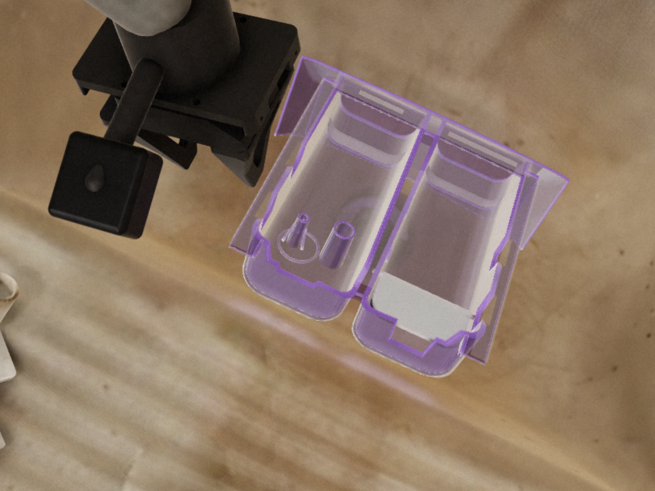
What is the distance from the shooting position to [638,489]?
0.68m

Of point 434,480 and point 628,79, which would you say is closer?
point 434,480

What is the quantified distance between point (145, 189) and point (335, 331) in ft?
1.05

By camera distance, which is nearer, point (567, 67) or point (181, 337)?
point (181, 337)

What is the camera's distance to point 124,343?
24.18 inches

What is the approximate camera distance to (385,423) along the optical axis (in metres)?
0.63

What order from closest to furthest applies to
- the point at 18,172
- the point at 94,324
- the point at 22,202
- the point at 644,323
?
1. the point at 94,324
2. the point at 22,202
3. the point at 18,172
4. the point at 644,323

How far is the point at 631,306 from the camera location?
79.6 cm

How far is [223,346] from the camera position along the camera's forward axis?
63.1 cm

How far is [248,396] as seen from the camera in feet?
2.03

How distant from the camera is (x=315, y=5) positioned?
799mm

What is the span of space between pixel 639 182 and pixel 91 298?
418 mm

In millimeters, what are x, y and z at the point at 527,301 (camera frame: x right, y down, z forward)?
(162, 45, 864)

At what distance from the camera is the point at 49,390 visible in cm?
58.4

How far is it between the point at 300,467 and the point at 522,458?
13.8 centimetres

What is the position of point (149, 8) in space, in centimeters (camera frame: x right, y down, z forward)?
(-8.0, -10.6, 48.1)

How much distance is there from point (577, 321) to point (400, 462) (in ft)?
0.93
